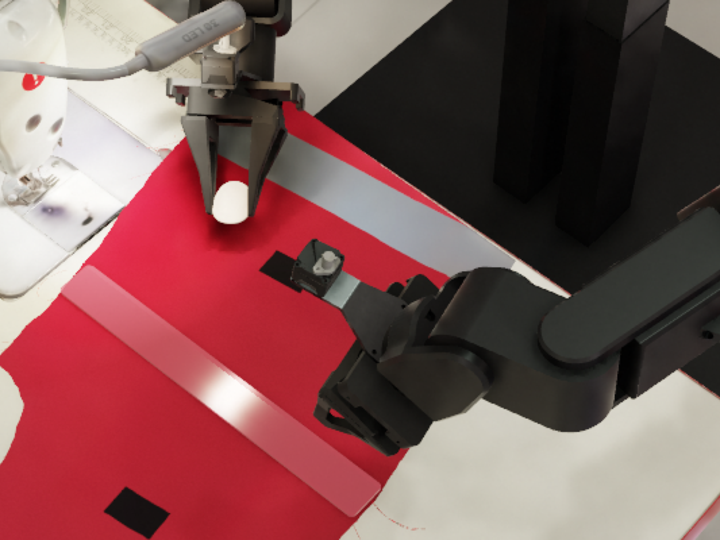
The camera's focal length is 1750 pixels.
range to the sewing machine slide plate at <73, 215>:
4.6 ft
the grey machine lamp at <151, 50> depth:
3.9 ft
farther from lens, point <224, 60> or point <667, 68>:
Point <667, 68>
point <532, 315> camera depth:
3.4 ft
